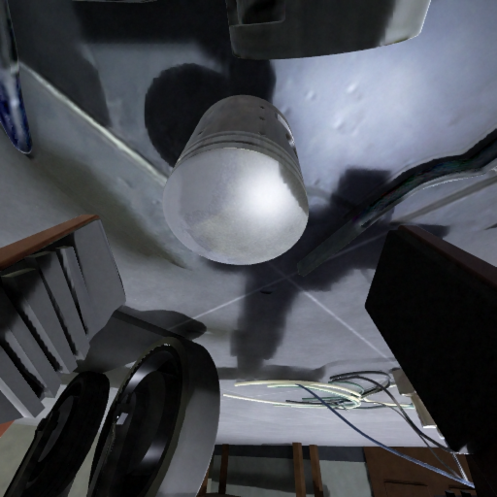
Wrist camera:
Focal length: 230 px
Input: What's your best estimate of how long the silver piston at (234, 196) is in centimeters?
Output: 7.4
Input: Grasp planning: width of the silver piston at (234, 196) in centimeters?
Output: 5.1
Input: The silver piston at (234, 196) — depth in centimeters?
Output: 7.6
